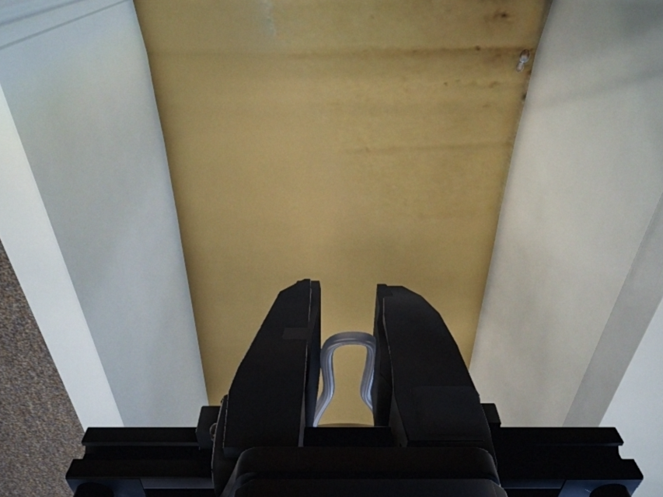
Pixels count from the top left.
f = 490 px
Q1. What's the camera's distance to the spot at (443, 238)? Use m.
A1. 0.228 m

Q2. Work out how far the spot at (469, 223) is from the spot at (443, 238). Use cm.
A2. 1.4 cm

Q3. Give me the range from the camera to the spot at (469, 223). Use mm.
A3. 225 mm

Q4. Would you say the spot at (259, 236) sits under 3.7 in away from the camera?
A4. No

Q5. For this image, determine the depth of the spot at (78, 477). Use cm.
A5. 8.1 cm

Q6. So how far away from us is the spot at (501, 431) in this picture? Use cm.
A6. 8.9 cm

